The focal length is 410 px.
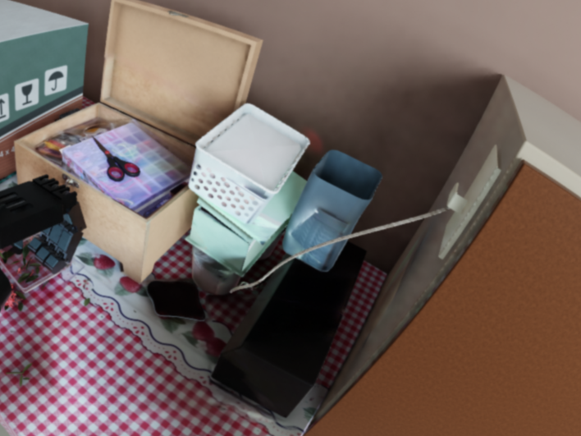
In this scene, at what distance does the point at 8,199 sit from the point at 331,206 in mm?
498

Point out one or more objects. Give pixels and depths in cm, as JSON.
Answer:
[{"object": "black case", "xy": [282, 375], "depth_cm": 54.5}, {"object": "plastic tub", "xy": [209, 272], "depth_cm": 70.9}, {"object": "purple plaid box", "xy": [137, 191], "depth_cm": 71.0}, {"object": "blue-grey plastic bin", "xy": [313, 213], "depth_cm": 65.0}, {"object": "white perforated basket", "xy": [199, 163], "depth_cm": 60.3}]

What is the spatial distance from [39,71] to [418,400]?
92.6cm

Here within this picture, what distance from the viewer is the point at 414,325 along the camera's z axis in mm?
444

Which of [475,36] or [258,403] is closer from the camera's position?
[258,403]

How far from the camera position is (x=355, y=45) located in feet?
2.522

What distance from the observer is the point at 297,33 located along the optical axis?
807mm

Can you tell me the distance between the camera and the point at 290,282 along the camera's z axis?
674 mm

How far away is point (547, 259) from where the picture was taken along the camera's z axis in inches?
13.41

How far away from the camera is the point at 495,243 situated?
0.360 m

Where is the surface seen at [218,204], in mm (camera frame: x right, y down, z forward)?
(-113, -21, 641)

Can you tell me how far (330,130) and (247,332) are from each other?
48.9 centimetres

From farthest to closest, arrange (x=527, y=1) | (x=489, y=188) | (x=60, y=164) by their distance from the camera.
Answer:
(x=60, y=164) > (x=527, y=1) > (x=489, y=188)

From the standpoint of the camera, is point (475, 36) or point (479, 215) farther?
point (475, 36)

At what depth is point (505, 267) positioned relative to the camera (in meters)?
0.365

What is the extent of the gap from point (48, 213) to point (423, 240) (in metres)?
0.608

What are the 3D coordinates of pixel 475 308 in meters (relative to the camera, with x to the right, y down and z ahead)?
(0.196, 0.095, 0.399)

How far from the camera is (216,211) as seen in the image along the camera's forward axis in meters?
0.656
